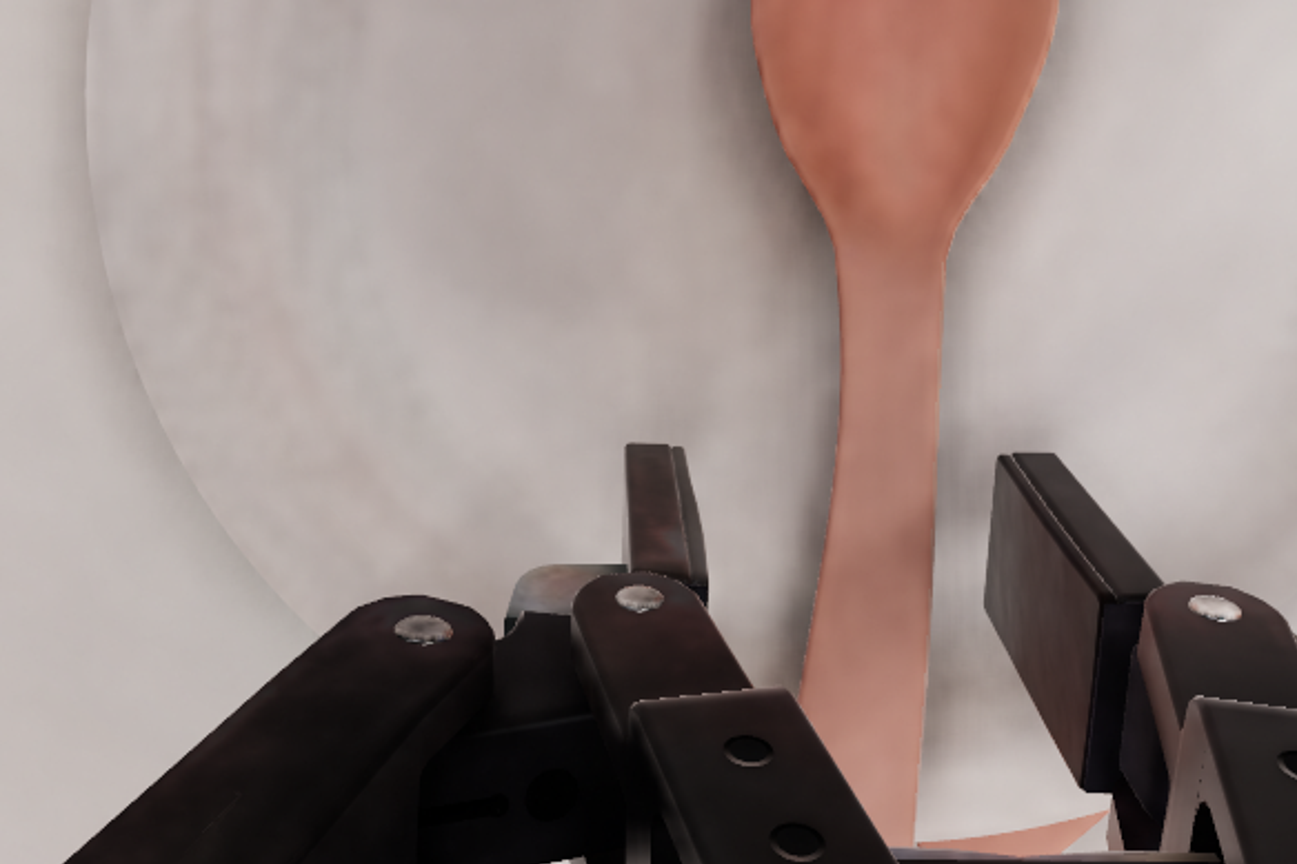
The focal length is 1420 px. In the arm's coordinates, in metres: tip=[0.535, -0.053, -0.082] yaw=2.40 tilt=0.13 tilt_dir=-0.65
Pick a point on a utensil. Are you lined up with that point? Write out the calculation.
Utensil: pixel (905, 56)
Where the gripper would land: (840, 494)
Gap right in the image ≈ 0.004 m
Gap up in the image ≈ 0.051 m
Image right, in the arm's axes = (cos(yaw), sin(yaw)) = (cos(2.40), sin(2.40)) = (-0.737, 0.675)
Image up, in the arm's axes = (-sin(yaw), cos(yaw)) = (-0.675, -0.737)
Move = gap right · image right + gap up · image up = 0.004 · (-0.737, 0.675) + 0.051 · (-0.675, -0.737) = (-0.037, -0.035) m
New position = tip + move = (0.535, -0.053) + (-0.037, -0.035) = (0.498, -0.088) m
Distance to move = √((-0.037)² + (-0.035)²) = 0.051 m
Lined up (within 0.02 m)? 0.051 ≥ 0.02, so no
